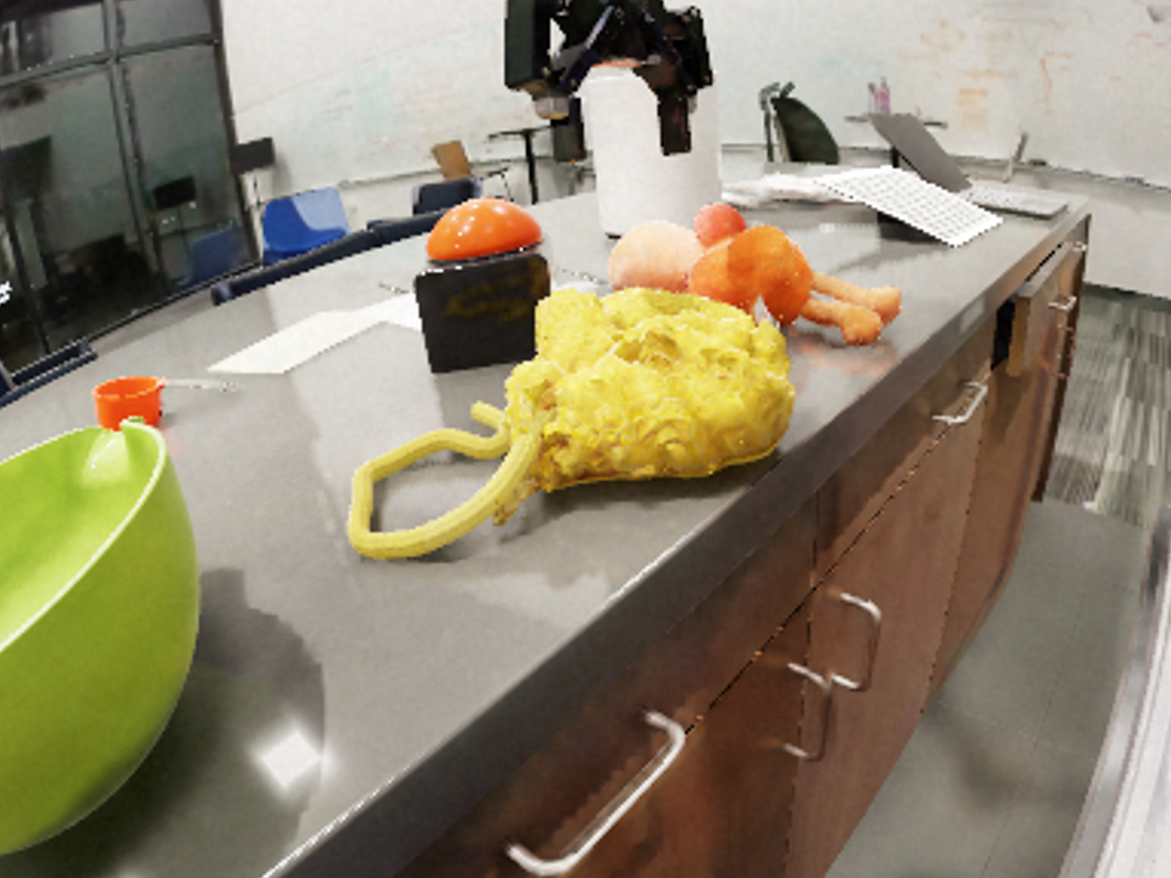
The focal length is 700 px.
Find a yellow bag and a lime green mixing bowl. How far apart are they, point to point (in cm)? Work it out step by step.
Yellow bag: at (686, 390), depth ≈ 30.5 cm
Lime green mixing bowl: at (71, 659), depth ≈ 12.7 cm
Gap in the image plane ≈ 18.1 cm
Depth gap = 30.5 - 12.7 = 17.8 cm
Distance = √(gap in the image plane² + depth gap²) = √(18.1² + 17.8²) = 25.4 cm
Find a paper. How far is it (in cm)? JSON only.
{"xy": [279, 353], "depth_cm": 57.7}
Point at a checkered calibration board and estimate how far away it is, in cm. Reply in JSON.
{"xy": [940, 215], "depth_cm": 86.5}
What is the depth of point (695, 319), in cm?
35.4
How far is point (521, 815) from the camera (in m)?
0.282
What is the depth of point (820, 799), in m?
0.735
